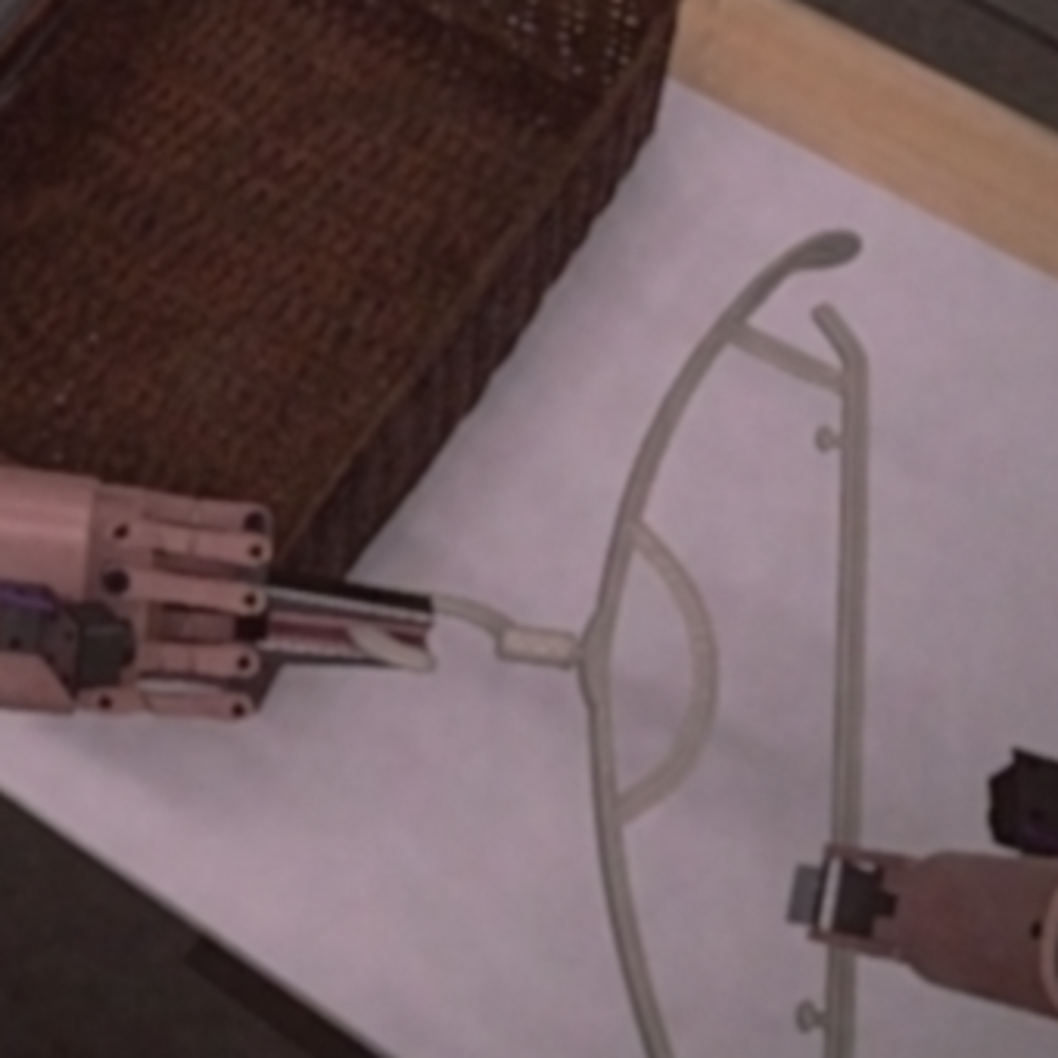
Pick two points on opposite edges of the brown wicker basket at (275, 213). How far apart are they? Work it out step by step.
Actual span ~ 28.2 cm
Opposite edges: (6, 32), (488, 389)
Span in pixels = sqrt((488 - 6)**2 + (389 - 32)**2) = 600 px
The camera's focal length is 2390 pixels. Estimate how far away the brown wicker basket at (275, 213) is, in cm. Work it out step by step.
Distance from the camera = focal length * actual span / span in pixels = 2390 * 28.2 / 600 = 112.3 cm
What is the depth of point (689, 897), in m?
1.04
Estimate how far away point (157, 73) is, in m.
1.25
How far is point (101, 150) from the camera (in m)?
1.23
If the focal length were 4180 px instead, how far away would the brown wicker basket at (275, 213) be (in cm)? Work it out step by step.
Distance from the camera = focal length * actual span / span in pixels = 4180 * 28.2 / 600 = 196.5 cm
